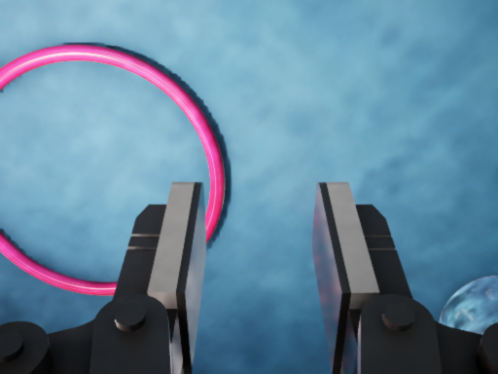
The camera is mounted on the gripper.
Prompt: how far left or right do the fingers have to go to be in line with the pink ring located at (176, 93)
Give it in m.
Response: 0.032 m left.

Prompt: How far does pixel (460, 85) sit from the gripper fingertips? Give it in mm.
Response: 145 mm.

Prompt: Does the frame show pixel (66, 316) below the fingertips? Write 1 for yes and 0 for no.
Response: 1.

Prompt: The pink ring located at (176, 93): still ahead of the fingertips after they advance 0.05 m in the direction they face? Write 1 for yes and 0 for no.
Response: 1

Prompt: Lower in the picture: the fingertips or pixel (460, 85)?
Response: The fingertips.

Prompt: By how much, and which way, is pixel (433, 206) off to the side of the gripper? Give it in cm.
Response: 7.9 cm right.

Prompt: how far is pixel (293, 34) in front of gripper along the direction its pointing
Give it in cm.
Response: 12.4 cm.

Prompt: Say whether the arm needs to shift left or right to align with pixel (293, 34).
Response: Right.

